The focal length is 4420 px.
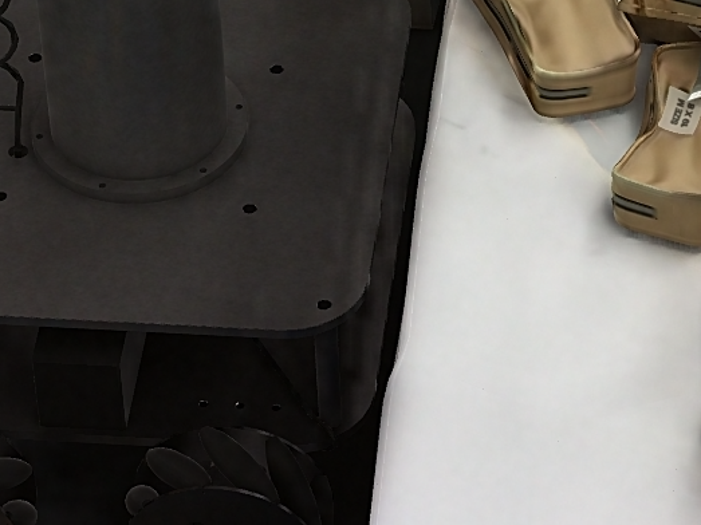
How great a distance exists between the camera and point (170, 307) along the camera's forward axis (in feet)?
12.318

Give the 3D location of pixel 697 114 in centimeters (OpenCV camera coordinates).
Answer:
(25.1, -10.7, 319.0)

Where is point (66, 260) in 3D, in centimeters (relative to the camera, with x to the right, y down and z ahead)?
(-24.3, -0.2, 380.3)

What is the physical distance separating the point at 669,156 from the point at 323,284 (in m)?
0.663

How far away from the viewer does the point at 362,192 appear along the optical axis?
12.643 ft

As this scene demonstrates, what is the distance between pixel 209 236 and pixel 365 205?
0.138 m

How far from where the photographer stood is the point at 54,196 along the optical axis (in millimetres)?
3864

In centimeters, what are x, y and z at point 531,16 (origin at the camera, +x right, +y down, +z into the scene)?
(13.4, -18.2, 327.9)

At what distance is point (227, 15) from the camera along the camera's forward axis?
403.8 centimetres

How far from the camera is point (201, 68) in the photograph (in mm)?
3811

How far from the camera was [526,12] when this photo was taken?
3.282 m

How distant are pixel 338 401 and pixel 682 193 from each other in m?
0.762

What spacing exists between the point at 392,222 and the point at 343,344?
0.541 ft

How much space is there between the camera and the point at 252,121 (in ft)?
12.888

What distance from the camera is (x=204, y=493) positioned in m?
3.743

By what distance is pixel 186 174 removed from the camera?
12.666ft
